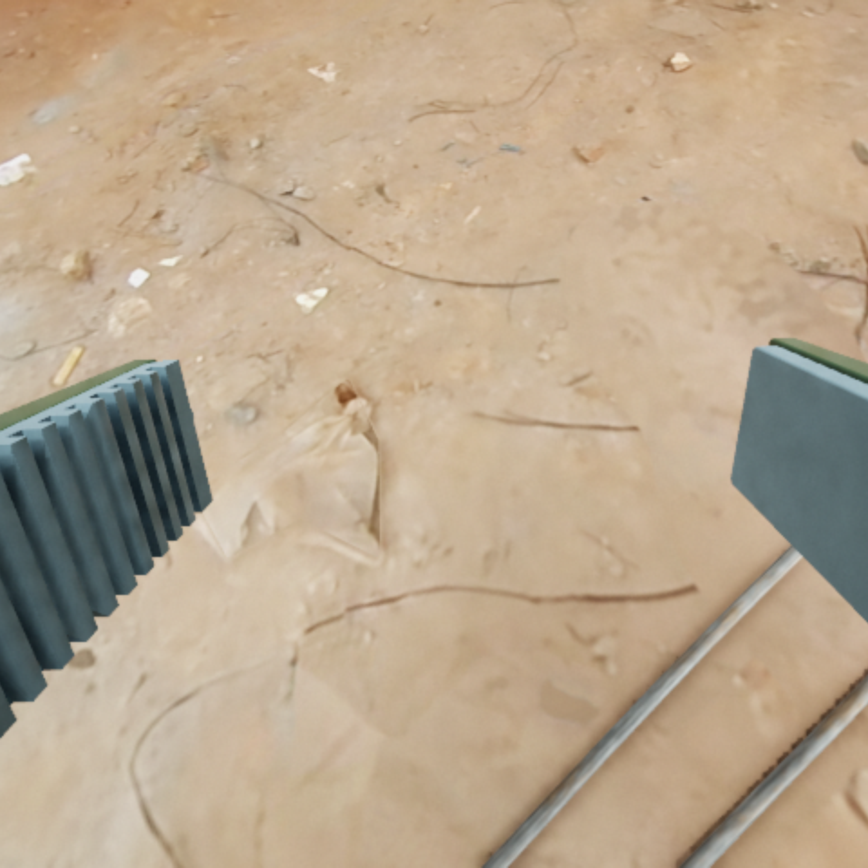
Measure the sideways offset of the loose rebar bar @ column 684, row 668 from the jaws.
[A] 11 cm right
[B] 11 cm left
A
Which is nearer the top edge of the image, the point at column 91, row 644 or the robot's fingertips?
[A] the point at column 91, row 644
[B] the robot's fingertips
B
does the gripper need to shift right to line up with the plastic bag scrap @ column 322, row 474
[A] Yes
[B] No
B
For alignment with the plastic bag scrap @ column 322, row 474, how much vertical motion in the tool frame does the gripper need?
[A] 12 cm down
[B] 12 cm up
A
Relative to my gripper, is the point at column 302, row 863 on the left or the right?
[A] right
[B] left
B
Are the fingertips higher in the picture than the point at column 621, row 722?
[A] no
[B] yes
B
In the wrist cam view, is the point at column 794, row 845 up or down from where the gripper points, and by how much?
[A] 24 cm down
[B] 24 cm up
A
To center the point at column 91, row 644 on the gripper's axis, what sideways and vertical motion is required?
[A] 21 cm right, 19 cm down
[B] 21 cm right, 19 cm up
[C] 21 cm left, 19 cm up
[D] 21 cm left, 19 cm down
D
